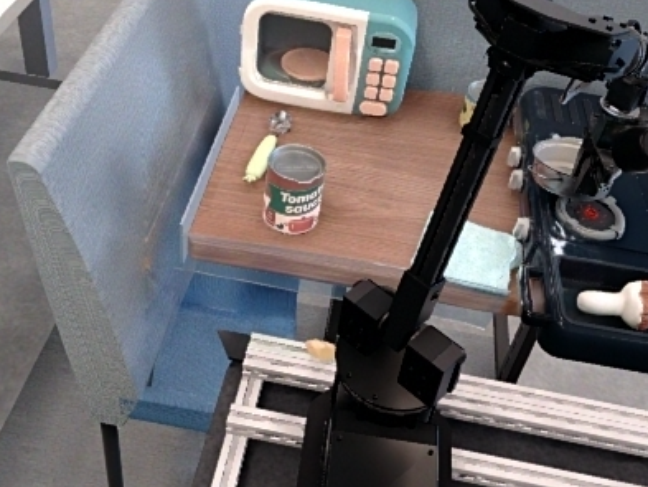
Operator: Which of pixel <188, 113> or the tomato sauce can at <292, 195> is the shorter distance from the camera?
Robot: The tomato sauce can at <292, 195>
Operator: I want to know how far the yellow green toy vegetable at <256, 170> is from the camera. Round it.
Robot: 96cm
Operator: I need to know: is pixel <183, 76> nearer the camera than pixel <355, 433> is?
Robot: No
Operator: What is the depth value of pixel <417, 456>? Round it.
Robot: 63cm
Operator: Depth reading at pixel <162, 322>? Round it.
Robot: 101cm
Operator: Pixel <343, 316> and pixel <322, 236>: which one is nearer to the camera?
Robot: Pixel <343, 316>
